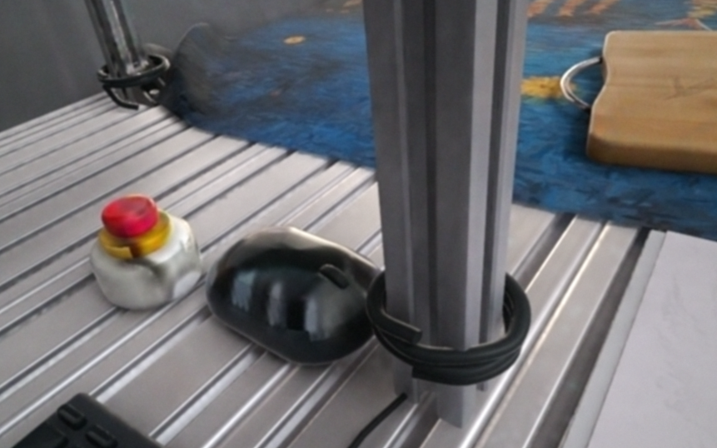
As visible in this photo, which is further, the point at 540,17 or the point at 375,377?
the point at 540,17

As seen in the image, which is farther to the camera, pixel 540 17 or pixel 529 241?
pixel 540 17

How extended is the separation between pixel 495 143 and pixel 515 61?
25 mm

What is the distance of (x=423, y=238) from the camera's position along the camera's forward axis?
6.48 inches

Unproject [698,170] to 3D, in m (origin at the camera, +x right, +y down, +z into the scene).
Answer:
(0.195, -0.031, 0.310)

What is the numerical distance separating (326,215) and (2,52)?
15.95 inches

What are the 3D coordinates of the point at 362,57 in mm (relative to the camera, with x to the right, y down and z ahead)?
(4, -179, 562)

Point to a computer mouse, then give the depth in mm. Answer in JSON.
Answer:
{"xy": [305, 272], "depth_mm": 221}

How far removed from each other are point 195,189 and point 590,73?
34.3 cm

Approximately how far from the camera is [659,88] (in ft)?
1.235

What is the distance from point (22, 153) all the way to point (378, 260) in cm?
35.5

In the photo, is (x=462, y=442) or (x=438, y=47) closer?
(x=438, y=47)

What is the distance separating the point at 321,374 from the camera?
0.218 m

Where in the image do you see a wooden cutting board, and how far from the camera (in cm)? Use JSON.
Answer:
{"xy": [684, 122], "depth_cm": 33.1}

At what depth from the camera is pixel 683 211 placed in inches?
11.17

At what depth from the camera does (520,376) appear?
0.209 metres

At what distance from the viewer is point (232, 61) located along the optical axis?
1.968 feet

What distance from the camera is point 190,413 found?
21.9cm

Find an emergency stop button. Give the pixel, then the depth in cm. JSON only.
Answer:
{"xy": [144, 261], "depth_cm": 24.8}

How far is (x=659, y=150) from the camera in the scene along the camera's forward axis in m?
0.312
